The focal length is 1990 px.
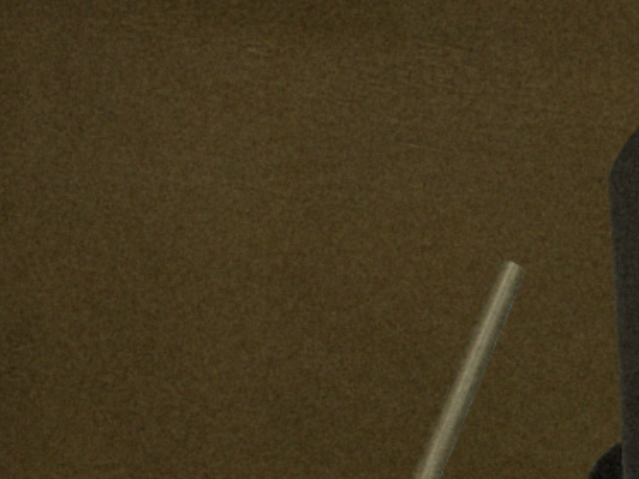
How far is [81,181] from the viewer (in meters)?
1.233

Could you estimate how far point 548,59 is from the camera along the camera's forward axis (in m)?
1.070

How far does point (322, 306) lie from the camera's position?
3.894ft

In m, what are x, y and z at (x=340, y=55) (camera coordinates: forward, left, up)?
(1.125, -0.012, 0.103)

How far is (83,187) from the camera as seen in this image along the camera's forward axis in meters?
1.234

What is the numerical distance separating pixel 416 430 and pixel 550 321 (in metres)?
0.118

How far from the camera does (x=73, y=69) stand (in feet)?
3.963

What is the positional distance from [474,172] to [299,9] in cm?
13.5

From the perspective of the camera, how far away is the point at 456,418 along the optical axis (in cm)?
36.7

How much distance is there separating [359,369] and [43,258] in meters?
0.222

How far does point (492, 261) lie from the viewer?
1126 millimetres

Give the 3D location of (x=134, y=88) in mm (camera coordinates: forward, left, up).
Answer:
(1193, 109, 89)

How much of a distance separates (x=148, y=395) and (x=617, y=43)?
0.399 m

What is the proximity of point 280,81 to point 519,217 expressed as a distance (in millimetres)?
159

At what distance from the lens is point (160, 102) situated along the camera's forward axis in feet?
3.898

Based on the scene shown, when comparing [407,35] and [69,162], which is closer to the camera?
[407,35]

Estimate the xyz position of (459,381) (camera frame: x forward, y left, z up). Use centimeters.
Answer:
(36.8, -2.6, -2.6)

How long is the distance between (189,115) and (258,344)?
0.146 m

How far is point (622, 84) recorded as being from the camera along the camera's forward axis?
1.056m
